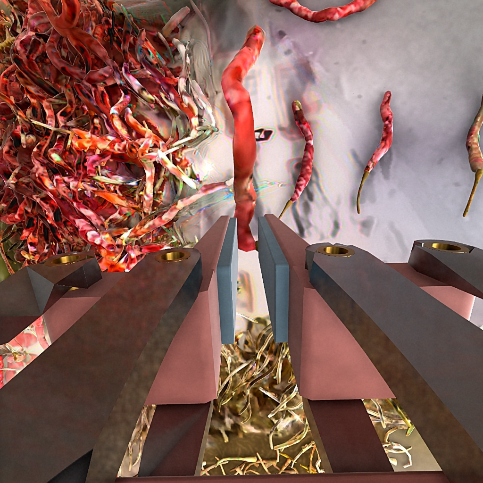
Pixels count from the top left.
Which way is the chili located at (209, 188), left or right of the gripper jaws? Pretty sure it's left.
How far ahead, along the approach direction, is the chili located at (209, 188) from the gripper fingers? Estimated 10.9cm.
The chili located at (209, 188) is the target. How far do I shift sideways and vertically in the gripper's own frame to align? Move the gripper 3.1cm left and 1.5cm up.
